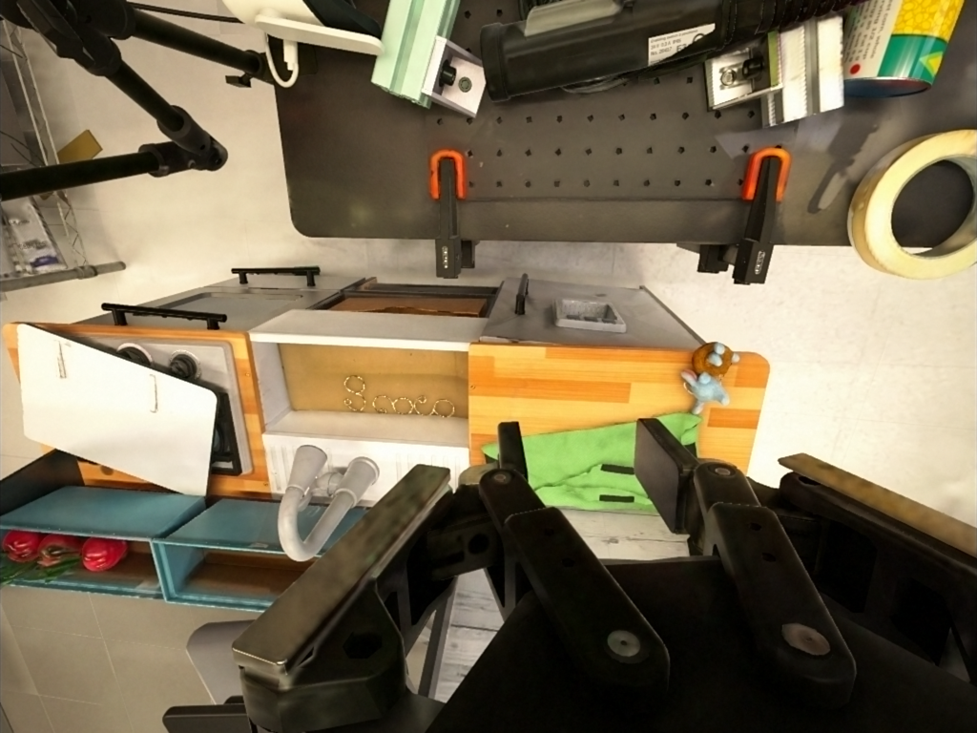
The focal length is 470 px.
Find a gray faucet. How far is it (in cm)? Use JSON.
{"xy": [304, 457], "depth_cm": 56.5}
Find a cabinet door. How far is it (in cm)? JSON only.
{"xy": [548, 317], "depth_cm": 78.8}
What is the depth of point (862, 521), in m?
0.100
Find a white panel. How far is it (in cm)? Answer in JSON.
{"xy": [138, 400], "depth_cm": 68.6}
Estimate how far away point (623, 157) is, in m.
0.402
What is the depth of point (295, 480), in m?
0.545
